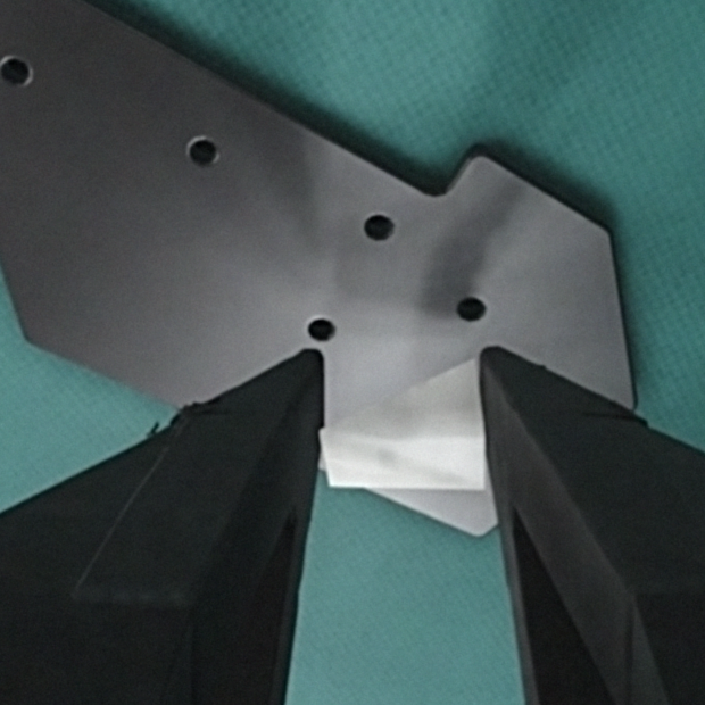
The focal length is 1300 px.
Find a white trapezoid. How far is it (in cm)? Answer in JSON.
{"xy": [382, 454], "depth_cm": 15.9}
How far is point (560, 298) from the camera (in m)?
0.17
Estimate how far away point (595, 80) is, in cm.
16.1
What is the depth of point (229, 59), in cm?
15.9
